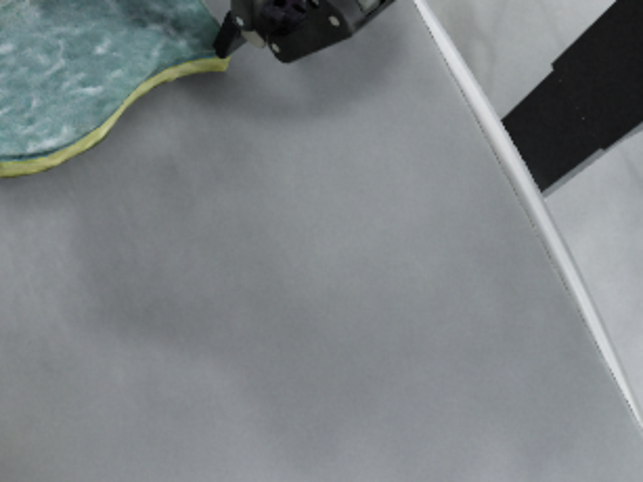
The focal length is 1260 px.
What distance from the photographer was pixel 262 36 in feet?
1.61

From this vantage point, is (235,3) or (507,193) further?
(507,193)

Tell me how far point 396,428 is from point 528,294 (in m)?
0.09

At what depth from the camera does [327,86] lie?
0.56 m

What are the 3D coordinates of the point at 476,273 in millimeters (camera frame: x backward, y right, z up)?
(-549, 67, -14)

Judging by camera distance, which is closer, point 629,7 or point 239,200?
point 239,200

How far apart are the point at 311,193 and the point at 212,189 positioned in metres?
0.04

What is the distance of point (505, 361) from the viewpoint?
0.54 metres

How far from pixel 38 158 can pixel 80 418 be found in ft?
0.34

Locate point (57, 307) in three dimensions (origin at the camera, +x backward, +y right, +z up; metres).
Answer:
(-0.501, -0.104, -0.026)

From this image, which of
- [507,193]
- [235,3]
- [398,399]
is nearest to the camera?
[235,3]

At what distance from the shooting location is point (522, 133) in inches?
44.08

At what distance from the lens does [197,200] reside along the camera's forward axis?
0.53 m

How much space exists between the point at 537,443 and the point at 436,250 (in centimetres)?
9.2

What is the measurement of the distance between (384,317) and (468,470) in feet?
0.23

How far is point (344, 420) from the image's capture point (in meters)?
0.52

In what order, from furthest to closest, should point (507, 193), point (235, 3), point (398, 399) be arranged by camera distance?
point (507, 193)
point (398, 399)
point (235, 3)

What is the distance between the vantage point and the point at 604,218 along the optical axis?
1.56 m

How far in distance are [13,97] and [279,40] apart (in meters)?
0.11

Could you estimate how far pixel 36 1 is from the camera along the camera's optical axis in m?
0.51

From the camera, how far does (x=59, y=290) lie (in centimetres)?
50.3

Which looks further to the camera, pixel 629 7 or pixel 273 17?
pixel 629 7

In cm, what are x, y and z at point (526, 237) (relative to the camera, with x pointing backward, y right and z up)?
(-56.0, 9.1, 0.1)
